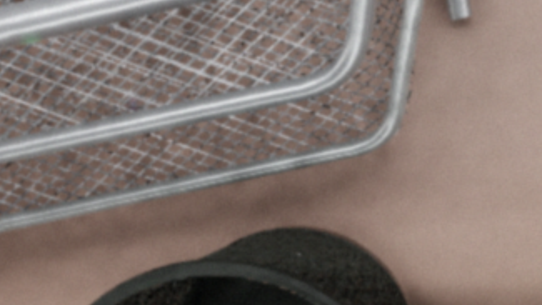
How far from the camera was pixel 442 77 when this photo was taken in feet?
0.819

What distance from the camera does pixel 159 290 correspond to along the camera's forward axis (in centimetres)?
22.0

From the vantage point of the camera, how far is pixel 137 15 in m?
0.100

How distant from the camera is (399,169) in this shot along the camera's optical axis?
0.831 feet

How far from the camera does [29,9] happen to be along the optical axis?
10.1cm

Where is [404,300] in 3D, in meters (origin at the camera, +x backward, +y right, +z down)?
(-0.243, 0.044, 0.049)

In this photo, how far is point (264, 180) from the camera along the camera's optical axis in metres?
0.264

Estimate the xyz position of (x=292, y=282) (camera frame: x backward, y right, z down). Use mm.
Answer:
(-164, 5, 28)

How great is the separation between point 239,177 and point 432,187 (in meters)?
0.072

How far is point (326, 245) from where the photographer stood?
0.749 ft

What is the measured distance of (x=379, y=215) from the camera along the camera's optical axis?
0.837ft

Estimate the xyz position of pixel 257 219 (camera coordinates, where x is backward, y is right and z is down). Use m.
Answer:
(-0.264, -0.004, 0.023)

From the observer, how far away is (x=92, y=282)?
27.8cm
